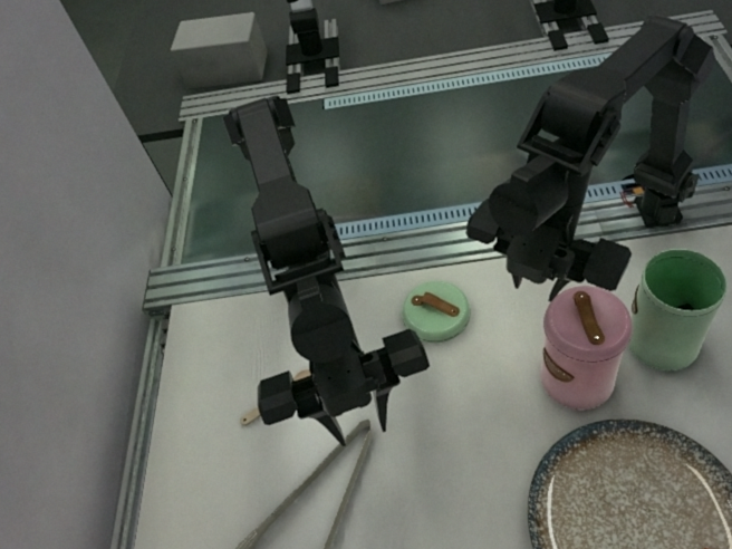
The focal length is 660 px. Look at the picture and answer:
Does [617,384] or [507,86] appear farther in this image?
[507,86]

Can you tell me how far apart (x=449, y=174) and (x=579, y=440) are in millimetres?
575

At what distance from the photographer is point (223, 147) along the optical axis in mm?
1421

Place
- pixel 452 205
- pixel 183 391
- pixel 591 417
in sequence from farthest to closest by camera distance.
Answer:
1. pixel 452 205
2. pixel 183 391
3. pixel 591 417

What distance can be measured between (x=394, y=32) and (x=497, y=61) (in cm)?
31.6

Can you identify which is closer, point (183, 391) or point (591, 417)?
point (591, 417)

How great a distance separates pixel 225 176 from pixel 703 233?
911 millimetres

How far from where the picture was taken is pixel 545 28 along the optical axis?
4.914ft

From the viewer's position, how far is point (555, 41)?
1.443m

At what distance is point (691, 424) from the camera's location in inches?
35.56

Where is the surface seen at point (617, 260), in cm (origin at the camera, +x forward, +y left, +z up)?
(72.3, -28.0, 1.6)

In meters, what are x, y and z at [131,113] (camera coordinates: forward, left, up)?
(1.603, 0.569, 0.391)

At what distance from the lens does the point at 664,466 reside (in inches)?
34.01

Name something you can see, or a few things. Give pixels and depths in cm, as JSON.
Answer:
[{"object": "green cup", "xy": [676, 281], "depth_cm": 94.6}, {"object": "pink cup", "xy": [576, 385], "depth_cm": 88.9}, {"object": "pink round lid", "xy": [568, 326], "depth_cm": 84.2}, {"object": "green round lid", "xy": [445, 311], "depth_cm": 104.9}, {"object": "rectangular box", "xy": [217, 60], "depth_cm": 155.2}]

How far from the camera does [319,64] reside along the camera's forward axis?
63.14 inches

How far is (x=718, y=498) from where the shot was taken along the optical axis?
82.8 centimetres

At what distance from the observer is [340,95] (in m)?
1.470

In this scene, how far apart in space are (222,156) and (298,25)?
0.366m
